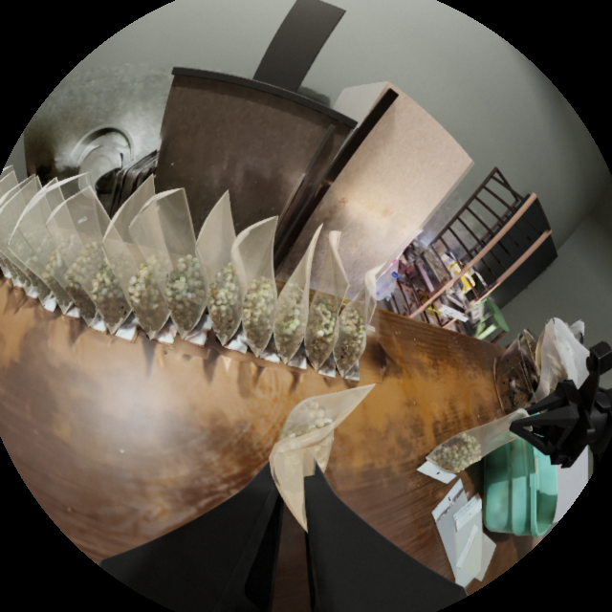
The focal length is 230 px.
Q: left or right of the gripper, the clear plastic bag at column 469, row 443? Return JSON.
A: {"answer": "right"}
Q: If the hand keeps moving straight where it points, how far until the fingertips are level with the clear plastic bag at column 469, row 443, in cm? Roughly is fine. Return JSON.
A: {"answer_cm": 10}
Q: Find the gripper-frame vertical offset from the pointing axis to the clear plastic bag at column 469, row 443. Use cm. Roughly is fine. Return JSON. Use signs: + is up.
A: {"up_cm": -11}
